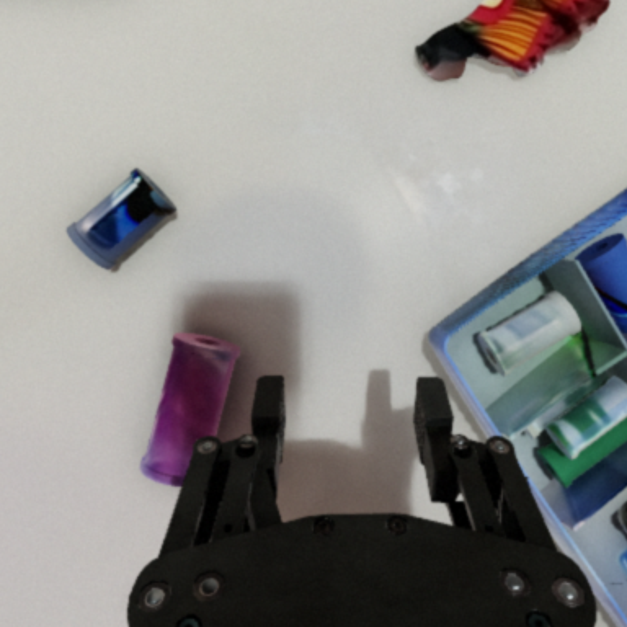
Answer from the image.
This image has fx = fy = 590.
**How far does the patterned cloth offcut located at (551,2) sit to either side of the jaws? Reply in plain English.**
Measured left/right from the fingertips, the patterned cloth offcut located at (551,2) sits 8.5cm right.

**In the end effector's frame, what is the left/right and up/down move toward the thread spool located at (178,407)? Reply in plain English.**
To line the gripper up with the thread spool located at (178,407) in its own frame, it should move 6.1cm left and 2.4cm down.

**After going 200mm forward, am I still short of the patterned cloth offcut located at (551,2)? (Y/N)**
N

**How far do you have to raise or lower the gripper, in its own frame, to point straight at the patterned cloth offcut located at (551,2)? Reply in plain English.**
The gripper's vertical error to the patterned cloth offcut located at (551,2), expressed in its own frame, is 10.6cm up.

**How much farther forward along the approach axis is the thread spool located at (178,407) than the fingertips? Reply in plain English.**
In the pointing direction, the distance still to close between the jaws and the thread spool located at (178,407) is 2.9cm.

